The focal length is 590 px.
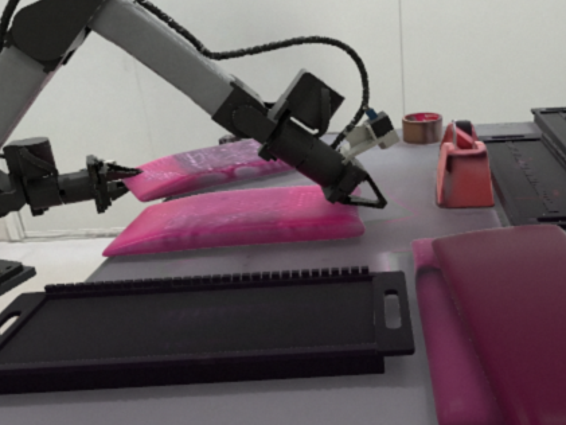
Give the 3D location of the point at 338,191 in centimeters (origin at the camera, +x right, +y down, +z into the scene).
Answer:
(7.8, -2.9, 82.5)

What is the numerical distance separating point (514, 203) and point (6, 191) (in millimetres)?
881

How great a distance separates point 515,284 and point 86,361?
16.94 inches

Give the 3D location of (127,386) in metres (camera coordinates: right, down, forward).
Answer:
(-0.149, 0.169, 0.599)

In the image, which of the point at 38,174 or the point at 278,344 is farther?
the point at 38,174

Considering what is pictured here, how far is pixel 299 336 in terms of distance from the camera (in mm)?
597

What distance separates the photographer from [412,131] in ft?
4.067

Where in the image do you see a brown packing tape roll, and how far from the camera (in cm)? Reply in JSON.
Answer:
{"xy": [425, 131], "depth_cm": 122.7}

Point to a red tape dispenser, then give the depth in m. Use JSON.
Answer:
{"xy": [467, 178], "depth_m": 0.881}

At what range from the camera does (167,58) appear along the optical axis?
2.505 feet

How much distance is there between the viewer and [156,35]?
29.66 inches

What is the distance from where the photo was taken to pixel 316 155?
2.712 feet

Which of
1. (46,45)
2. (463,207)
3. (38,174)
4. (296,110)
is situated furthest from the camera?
(38,174)

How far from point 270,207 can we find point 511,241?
1.226ft

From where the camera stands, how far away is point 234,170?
112.2cm

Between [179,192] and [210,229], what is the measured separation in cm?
25.5

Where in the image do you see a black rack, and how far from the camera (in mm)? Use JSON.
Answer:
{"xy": [81, 322], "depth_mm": 683}

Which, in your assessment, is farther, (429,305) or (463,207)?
(463,207)

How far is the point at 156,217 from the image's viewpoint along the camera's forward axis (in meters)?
0.945

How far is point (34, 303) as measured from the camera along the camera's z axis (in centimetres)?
72.6
